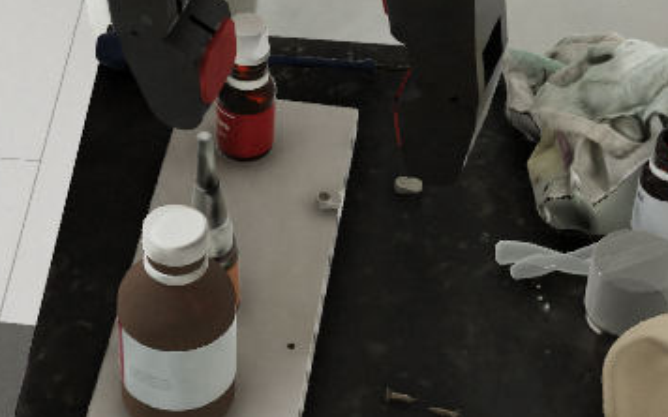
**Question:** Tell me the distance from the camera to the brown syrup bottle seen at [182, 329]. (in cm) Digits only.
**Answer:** 89.5

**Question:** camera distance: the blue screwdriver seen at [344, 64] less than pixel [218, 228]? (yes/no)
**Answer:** No

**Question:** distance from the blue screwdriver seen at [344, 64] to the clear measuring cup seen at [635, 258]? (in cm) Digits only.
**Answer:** 23.5

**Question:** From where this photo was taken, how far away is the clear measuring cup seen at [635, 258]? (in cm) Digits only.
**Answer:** 101.6

